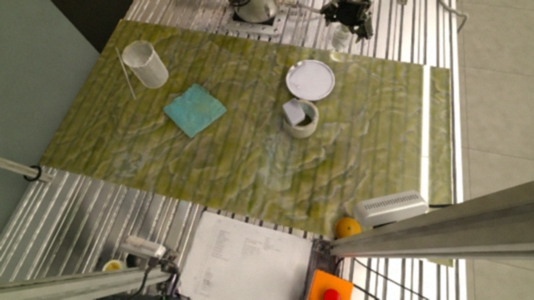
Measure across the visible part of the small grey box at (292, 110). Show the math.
Physical size ≈ 6.8 cm
Edges: (287, 101), (299, 122)
Apparent size = √((299 - 287)² + (122 - 101)²) = 24 px
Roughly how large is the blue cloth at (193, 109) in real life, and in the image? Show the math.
Physical size ≈ 14.5 cm
Edges: (176, 124), (212, 95)
Apparent size = √((212 - 176)² + (124 - 95)²) = 46 px
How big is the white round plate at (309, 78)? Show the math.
Physical size ≈ 15.3 cm
Edges: (286, 80), (334, 80)
Apparent size = 334 - 286 = 48 px
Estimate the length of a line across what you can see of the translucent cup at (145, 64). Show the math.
Physical size ≈ 8.7 cm
Edges: (135, 74), (156, 54)
Apparent size = √((156 - 135)² + (74 - 54)²) = 29 px
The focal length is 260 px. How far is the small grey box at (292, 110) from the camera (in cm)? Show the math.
Depth = focal length × physical size / apparent size = 260 × 6.8 / 24 = 73.7 cm
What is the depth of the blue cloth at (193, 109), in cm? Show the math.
Depth = focal length × physical size / apparent size = 260 × 14.5 / 46 = 82.0 cm
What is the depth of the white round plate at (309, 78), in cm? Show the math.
Depth = focal length × physical size / apparent size = 260 × 15.3 / 48 = 82.9 cm
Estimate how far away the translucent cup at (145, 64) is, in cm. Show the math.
Depth = focal length × physical size / apparent size = 260 × 8.7 / 29 = 78.0 cm
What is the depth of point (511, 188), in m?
0.141
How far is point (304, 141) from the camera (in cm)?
76.3
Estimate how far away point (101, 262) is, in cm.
67.0
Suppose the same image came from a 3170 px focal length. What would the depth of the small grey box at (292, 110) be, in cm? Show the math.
Depth = focal length × physical size / apparent size = 3170 × 6.8 / 24 = 898.2 cm
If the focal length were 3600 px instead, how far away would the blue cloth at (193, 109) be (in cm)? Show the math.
Depth = focal length × physical size / apparent size = 3600 × 14.5 / 46 = 1134.8 cm
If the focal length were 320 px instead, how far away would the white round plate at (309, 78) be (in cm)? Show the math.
Depth = focal length × physical size / apparent size = 320 × 15.3 / 48 = 102.0 cm
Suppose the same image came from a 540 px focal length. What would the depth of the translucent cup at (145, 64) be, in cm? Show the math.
Depth = focal length × physical size / apparent size = 540 × 8.7 / 29 = 162.0 cm
